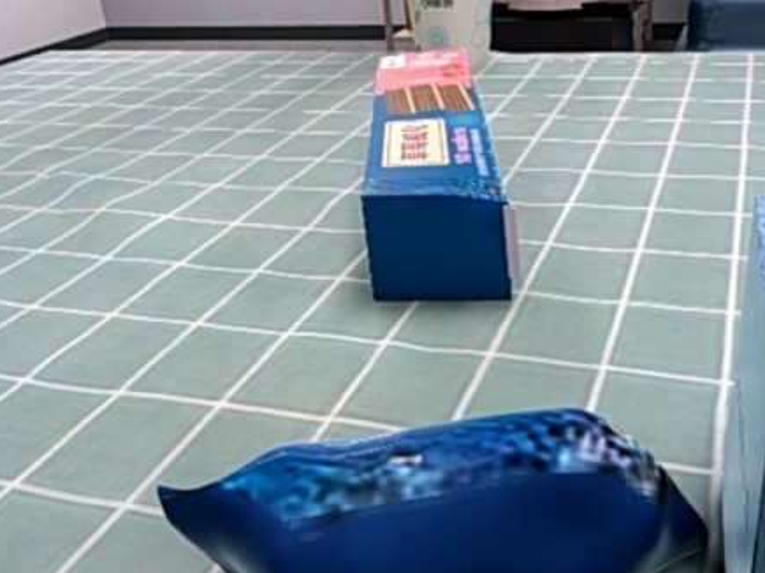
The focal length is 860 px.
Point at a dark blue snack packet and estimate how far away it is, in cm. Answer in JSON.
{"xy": [368, 514], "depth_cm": 17.3}
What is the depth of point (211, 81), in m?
0.69
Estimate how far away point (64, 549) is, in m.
0.22
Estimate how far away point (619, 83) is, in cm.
60.2
